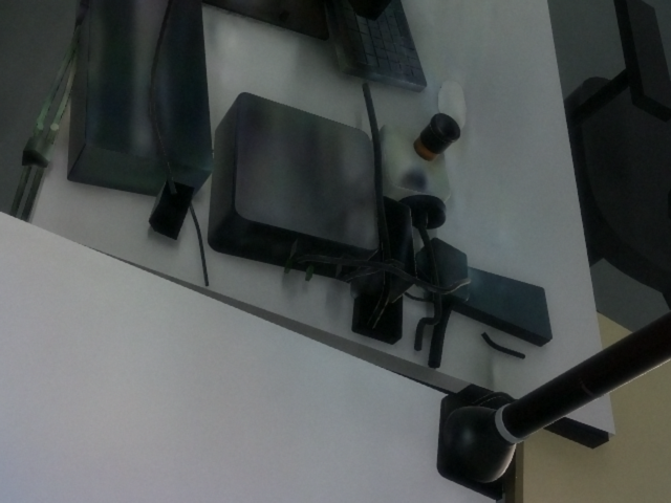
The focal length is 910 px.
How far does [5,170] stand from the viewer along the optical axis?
157.5 cm

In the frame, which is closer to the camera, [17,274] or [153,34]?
[17,274]

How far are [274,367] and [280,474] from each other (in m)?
0.085

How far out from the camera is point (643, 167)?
1.715 metres

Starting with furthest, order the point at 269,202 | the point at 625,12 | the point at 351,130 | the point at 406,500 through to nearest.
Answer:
the point at 625,12 → the point at 351,130 → the point at 269,202 → the point at 406,500

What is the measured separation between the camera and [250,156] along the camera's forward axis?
2.574 feet

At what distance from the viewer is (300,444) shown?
68.5cm

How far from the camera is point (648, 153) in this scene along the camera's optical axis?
175.1cm

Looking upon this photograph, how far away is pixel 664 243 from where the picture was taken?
5.300 feet

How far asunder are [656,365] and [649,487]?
1.250ft

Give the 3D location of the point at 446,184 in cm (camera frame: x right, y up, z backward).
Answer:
(11.0, 6.6, -90.9)

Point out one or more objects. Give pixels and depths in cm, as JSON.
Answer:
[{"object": "dark teal block", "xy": [488, 306], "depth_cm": 89.3}, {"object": "small computer", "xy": [312, 163], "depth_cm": 82.0}]

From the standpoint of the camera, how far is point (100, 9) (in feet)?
2.581

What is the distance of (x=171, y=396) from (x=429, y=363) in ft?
0.896

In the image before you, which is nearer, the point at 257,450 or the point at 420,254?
the point at 257,450

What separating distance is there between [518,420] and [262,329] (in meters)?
0.212

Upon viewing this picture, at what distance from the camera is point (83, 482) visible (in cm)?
58.7

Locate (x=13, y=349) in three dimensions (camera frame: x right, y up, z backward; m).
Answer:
(-0.215, -0.066, -0.609)
